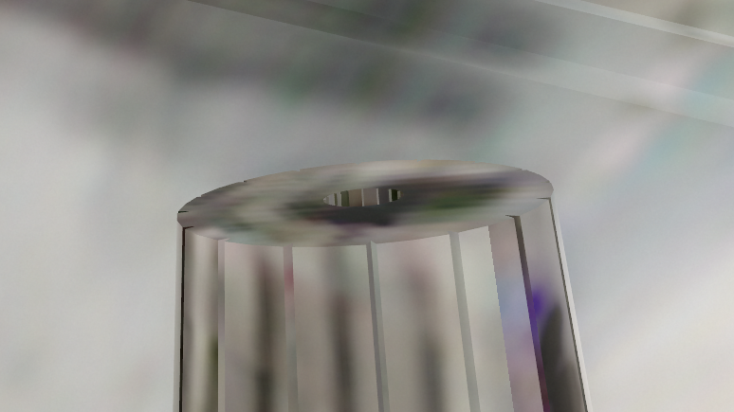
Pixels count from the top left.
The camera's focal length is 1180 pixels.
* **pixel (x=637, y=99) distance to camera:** 14 cm
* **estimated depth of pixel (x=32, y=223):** 14 cm
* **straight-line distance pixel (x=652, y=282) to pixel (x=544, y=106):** 3 cm
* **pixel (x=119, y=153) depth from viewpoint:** 14 cm
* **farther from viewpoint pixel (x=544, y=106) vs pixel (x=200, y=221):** pixel (x=544, y=106)
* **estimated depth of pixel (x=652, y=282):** 14 cm
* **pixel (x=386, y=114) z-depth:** 14 cm
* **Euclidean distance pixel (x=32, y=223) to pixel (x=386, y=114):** 4 cm
